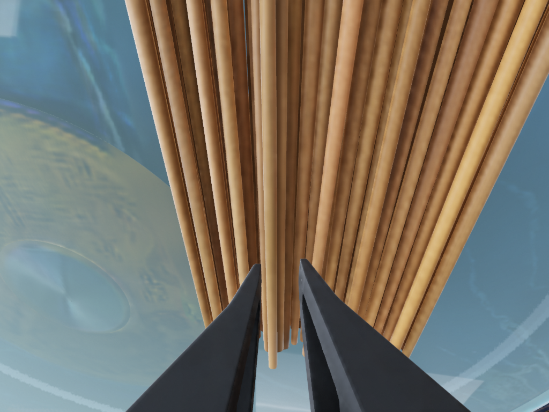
closer_to_gripper the chopstick at x=347, y=24 vs the point at x=378, y=175:
the point at x=378, y=175
planar gripper move to the thin wooden stick at x=311, y=43:
right: 1 centimeter and up: 9 centimeters
lens-to-thin wooden stick at x=311, y=43 distance:
10 centimeters
Cam-frame TCP up/down to face the point at x=269, y=341:
down
the point at x=501, y=150 lateral side vs the fingertips:
right
the point at x=269, y=341 along-axis offset from the jaw tips:
2 centimeters
